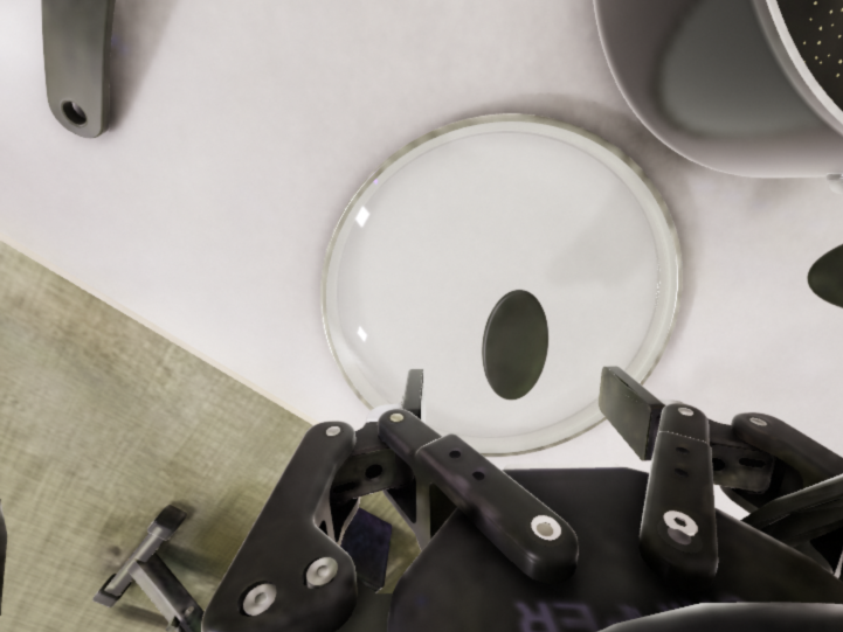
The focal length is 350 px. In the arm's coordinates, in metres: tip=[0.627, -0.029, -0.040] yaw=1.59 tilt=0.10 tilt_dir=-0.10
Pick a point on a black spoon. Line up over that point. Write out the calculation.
Black spoon: at (80, 70)
Going straight down, the gripper lands at: (501, 357)
Offset right in the picture ≈ -0.213 m
Offset up in the picture ≈ 0.140 m
Picture right, in the arm's axes = (cos(yaw), sin(yaw)) = (cos(1.59), sin(1.59)) = (-0.019, 1.000)
Picture up, in the arm's axes = (-sin(yaw), cos(yaw)) = (-1.000, -0.019)
Move = offset right × picture right + offset up × picture up = -0.213 × (-0.019, 1.000) + 0.140 × (-1.000, -0.019) = (-0.136, -0.216) m
New position = tip + move = (0.627, -0.029) + (-0.136, -0.216) = (0.491, -0.245) m
Distance to move = √((-0.136)² + (-0.216)²) = 0.255 m
Already lined up (within 0.02 m)? 0.255 ≥ 0.02, so no
